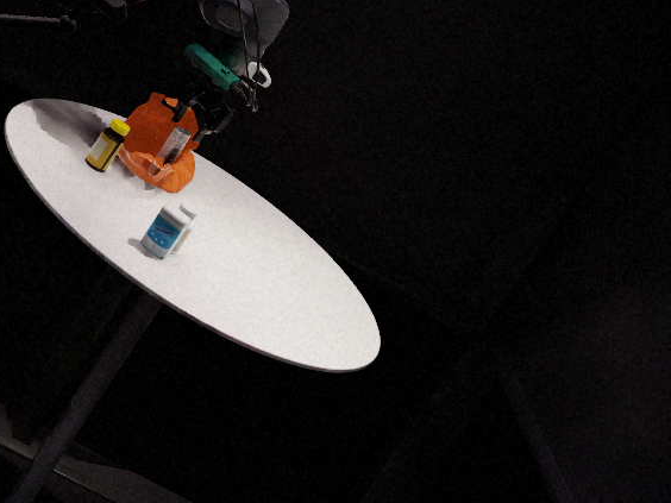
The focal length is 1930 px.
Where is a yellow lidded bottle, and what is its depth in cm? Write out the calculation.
Position in the image: (102, 150)
Endpoints: (92, 168), (116, 132)
Apparent span = √((116 − 92)² + (168 − 132)²) = 43 px
True span ≈ 9.0 cm
Depth = focal length × true span / apparent span = 1930 × 9.0 / 43 = 404.0 cm
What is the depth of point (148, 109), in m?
4.080
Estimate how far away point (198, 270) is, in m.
3.766
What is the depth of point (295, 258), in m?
4.171
